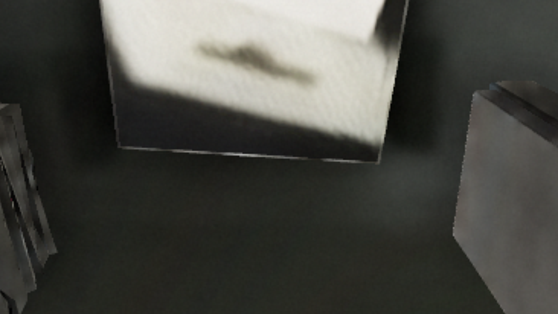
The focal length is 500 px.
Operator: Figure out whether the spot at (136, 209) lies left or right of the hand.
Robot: My answer: left.
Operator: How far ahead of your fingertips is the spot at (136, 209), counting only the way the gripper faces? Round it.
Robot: 2cm or so.
